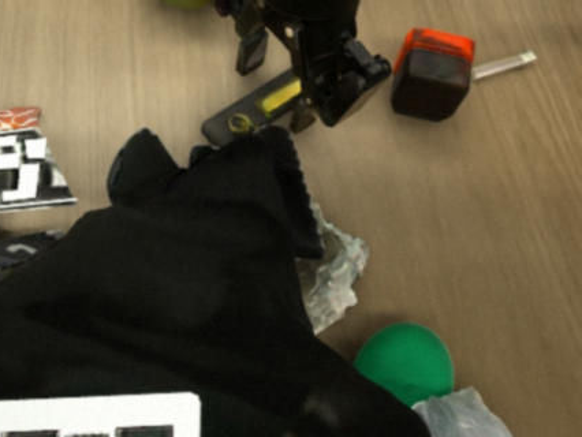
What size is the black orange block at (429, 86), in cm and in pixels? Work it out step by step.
True span ≈ 6.3 cm
Opposite edges: (422, 119), (441, 31)
Span in the image = √((441 − 422)² + (119 − 31)²) = 90 px
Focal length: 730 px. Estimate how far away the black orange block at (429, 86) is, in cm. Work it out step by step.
Depth = focal length × true span / span in the image = 730 × 6.3 / 90 = 51.1 cm
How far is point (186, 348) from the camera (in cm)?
28.0
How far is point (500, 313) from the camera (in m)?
0.473
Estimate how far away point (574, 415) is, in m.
0.447
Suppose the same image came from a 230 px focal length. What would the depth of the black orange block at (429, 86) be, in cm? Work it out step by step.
Depth = focal length × true span / span in the image = 230 × 6.3 / 90 = 16.1 cm
